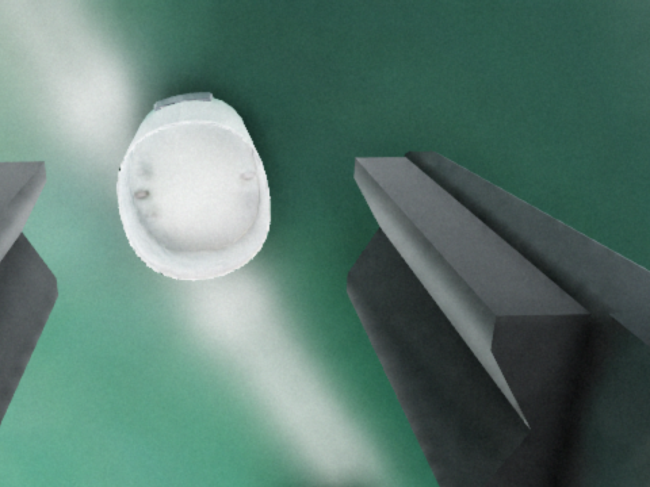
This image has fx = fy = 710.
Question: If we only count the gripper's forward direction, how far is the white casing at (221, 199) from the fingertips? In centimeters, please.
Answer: 3.1 centimeters in the pointing direction.

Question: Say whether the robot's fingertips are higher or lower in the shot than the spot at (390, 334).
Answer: The robot's fingertips are higher in the shot.

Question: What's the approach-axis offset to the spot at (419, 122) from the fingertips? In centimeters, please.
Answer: Roughly 5.5 centimeters.

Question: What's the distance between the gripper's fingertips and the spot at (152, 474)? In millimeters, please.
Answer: I estimate 105 millimeters.

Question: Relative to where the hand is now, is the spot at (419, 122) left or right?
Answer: I'd say right.

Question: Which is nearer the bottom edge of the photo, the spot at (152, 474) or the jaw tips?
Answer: The spot at (152, 474) is closer to the bottom edge than the jaw tips.

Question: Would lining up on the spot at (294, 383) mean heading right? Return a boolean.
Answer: true

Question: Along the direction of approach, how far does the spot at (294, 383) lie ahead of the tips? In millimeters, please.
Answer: It's 54 millimeters.

